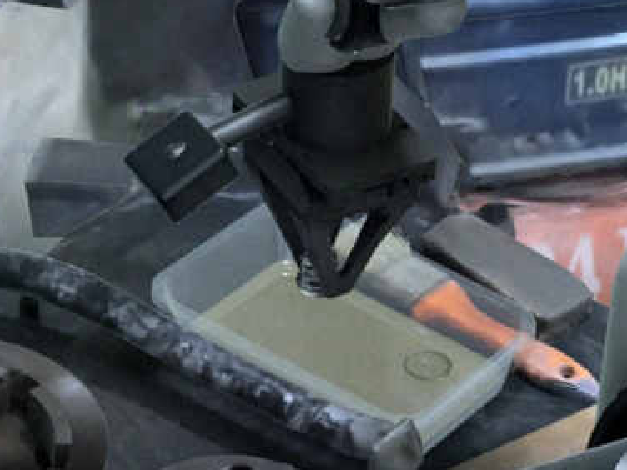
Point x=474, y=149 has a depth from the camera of 7.9 feet.
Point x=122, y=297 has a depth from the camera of 4.9 feet.
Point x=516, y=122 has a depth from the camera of 7.9 feet.
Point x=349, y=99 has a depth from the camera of 4.8 feet.
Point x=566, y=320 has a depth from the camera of 5.1 feet.
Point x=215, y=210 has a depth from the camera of 5.4 feet.
